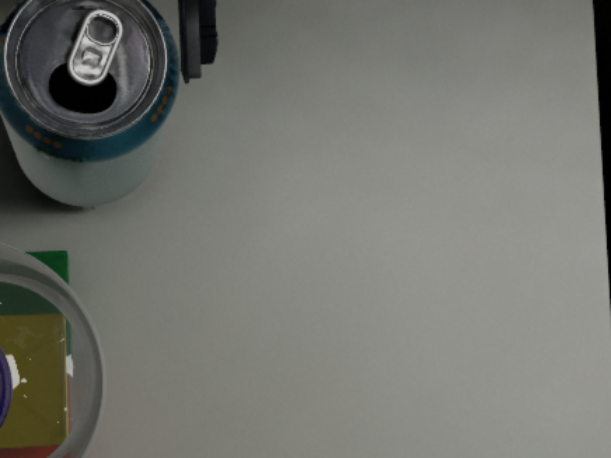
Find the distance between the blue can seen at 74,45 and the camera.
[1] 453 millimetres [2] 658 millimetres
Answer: 1
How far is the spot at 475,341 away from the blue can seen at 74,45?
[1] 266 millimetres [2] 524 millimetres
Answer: 1
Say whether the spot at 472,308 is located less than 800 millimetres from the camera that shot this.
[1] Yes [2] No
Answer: 1
